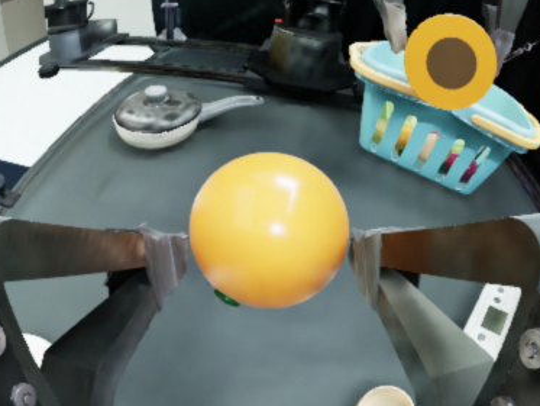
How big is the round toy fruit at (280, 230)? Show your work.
Real size ~ 5.1 cm
Opposite edges: (190, 230), (348, 230)
Size in the image = 348 - 190 = 158 px
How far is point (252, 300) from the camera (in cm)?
8.8
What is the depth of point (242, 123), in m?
0.412
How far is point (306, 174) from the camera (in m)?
0.093
